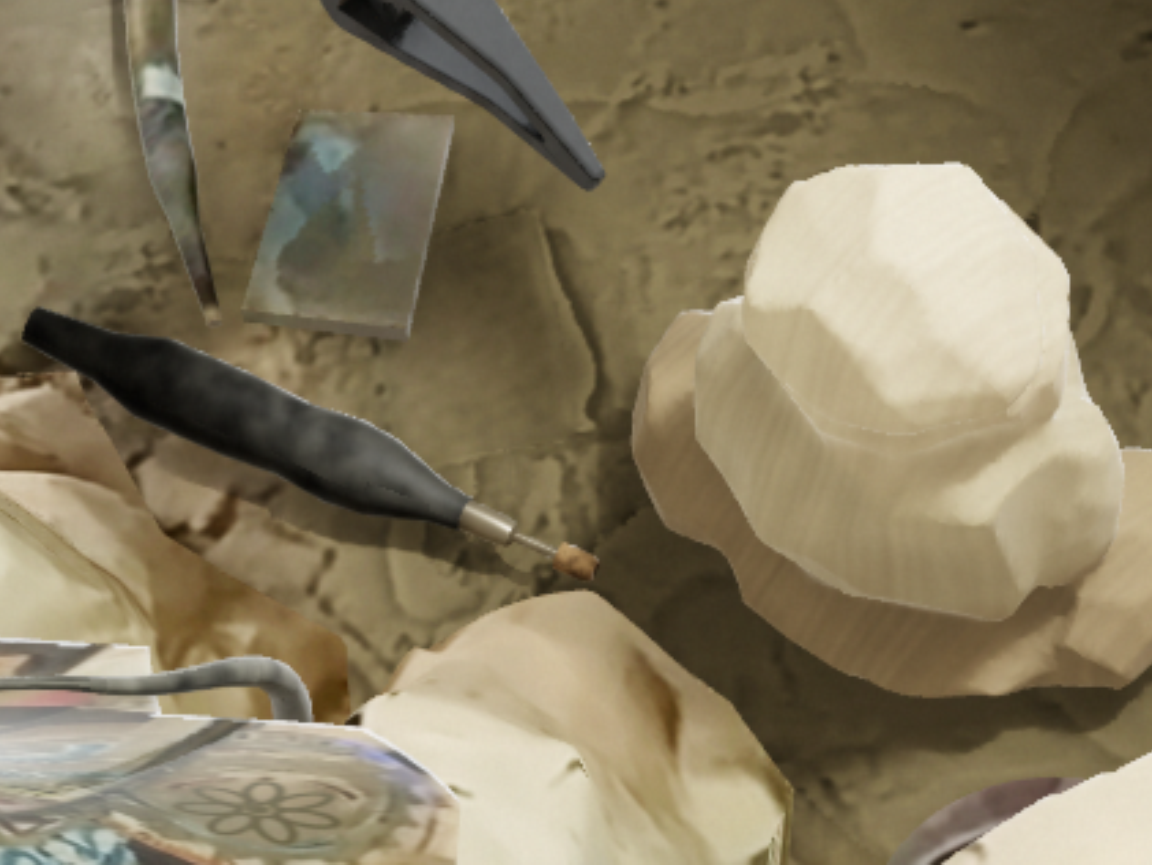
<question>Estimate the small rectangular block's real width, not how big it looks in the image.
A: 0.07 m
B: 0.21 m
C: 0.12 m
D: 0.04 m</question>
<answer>D</answer>
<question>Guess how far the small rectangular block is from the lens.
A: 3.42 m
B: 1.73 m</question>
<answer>B</answer>
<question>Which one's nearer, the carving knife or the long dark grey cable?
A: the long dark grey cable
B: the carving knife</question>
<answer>A</answer>
